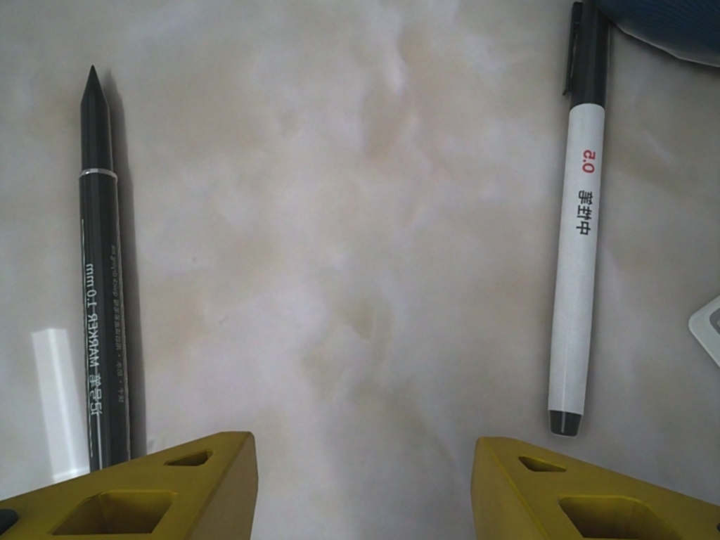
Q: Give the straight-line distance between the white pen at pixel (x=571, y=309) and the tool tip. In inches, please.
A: That's about 3.3 inches.
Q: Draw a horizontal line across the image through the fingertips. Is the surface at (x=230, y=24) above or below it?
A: In the image, the surface at (x=230, y=24) is above the fingertips.
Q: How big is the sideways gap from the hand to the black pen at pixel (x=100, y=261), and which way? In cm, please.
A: 7.5 centimeters left, roughly.
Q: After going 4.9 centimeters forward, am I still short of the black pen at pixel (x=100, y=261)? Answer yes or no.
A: Yes.
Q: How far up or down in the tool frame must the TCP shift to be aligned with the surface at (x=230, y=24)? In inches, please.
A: It's 2.4 inches up.
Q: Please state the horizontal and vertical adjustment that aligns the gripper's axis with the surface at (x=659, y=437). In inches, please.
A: It's 3.1 inches right and 1.5 inches down in the gripper's frame.
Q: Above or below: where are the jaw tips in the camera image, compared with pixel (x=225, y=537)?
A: The jaw tips appear above pixel (x=225, y=537) in the camera image.
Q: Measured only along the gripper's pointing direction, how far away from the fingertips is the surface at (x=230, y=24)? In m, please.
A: The surface at (x=230, y=24): 0.138 meters.
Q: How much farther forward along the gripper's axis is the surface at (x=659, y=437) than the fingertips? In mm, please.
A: Roughly 47 millimeters ahead of the tips.
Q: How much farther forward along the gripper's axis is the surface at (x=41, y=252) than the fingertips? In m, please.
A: 0.083 meters ahead.
